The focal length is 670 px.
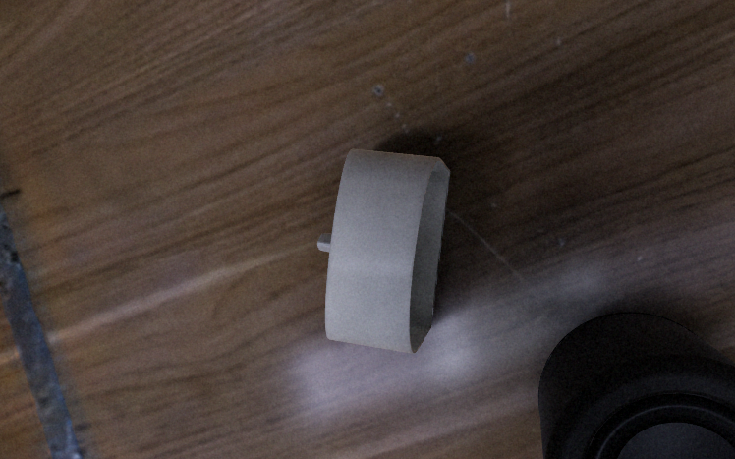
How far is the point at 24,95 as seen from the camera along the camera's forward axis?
37.1 centimetres

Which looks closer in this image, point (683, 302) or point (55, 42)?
point (683, 302)

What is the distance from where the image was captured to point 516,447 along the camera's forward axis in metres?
0.314

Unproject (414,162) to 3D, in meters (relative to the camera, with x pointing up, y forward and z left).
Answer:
(0.026, 0.257, -0.018)

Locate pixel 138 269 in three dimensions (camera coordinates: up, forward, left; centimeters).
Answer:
(-2.1, 35.7, 12.2)

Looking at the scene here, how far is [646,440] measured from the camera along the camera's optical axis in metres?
0.208

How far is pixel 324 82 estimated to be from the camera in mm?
331

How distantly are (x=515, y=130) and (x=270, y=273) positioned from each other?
138 millimetres

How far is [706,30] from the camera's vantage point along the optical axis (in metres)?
0.292

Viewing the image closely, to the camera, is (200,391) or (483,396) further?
(200,391)

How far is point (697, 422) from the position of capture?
0.678 ft

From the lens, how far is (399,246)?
0.237 metres

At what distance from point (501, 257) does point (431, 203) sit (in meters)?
0.041

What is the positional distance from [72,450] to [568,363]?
0.890 ft

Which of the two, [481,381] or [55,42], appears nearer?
[481,381]

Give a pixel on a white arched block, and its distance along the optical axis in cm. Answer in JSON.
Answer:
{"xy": [396, 197], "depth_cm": 24.3}

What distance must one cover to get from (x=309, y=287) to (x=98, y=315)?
12.0 cm

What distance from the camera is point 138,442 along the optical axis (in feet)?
1.176
